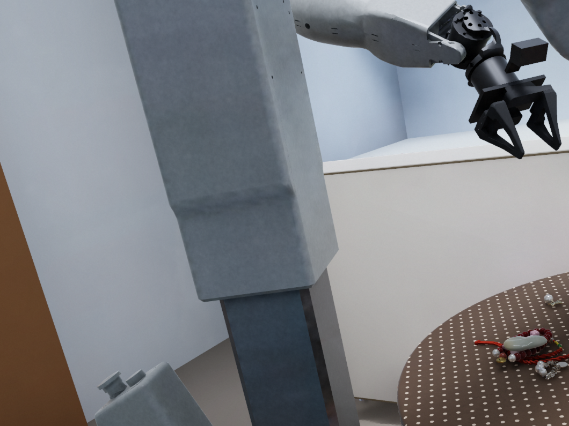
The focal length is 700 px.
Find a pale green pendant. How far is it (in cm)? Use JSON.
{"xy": [512, 346], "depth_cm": 69.8}
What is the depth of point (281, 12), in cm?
85.7
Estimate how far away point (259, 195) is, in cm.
81.2
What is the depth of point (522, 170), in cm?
160.8
